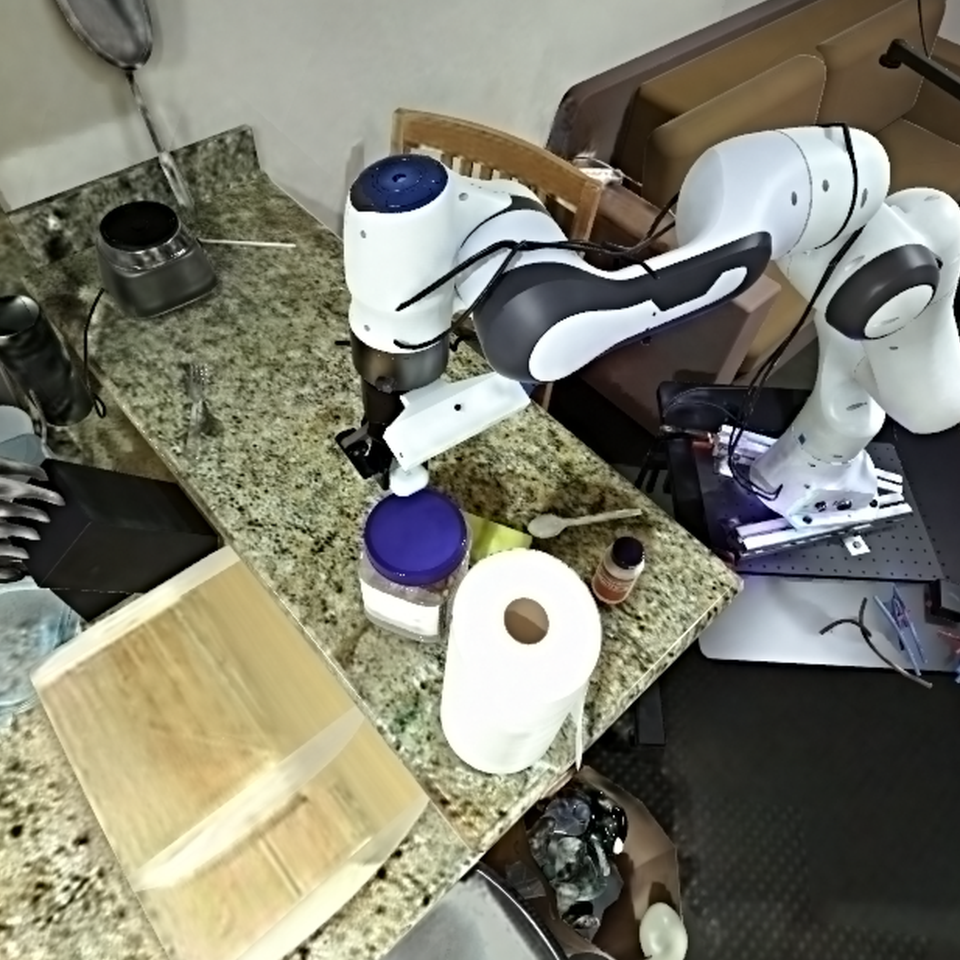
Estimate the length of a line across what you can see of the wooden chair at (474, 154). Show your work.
Actual span ≈ 47.7 cm
Edges: (392, 116), (595, 212)
Span in pixels = √((595 − 392)² + (212 − 116)²) = 225 px
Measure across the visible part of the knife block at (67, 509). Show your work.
Actual span ≈ 16.6 cm
Edges: (52, 591), (77, 463)
Span in pixels = √((77 − 52)² + (591 − 463)²) = 130 px
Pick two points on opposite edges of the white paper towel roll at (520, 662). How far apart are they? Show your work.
Actual span ≈ 13.8 cm
Edges: (446, 653), (594, 671)
Span in pixels = √((594 − 446)² + (671 − 653)²) = 149 px
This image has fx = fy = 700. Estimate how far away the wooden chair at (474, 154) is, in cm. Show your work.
Distance from the camera = focal length × actual span ÷ span in pixels = 700 × 47.7 ÷ 225 = 148.4 cm
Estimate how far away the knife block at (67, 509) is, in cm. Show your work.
Distance from the camera = focal length × actual span ÷ span in pixels = 700 × 16.6 ÷ 130 = 89.4 cm
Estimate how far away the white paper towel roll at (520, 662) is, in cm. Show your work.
Distance from the camera = focal length × actual span ÷ span in pixels = 700 × 13.8 ÷ 149 = 64.8 cm
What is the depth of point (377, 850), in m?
0.834
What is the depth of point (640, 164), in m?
2.097
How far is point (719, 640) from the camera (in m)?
1.151
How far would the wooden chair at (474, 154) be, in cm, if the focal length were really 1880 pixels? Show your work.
Distance from the camera = focal length × actual span ÷ span in pixels = 1880 × 47.7 ÷ 225 = 398.6 cm
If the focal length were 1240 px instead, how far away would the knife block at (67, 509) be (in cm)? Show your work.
Distance from the camera = focal length × actual span ÷ span in pixels = 1240 × 16.6 ÷ 130 = 158.3 cm
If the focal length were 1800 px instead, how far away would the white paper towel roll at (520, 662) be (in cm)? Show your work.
Distance from the camera = focal length × actual span ÷ span in pixels = 1800 × 13.8 ÷ 149 = 166.7 cm
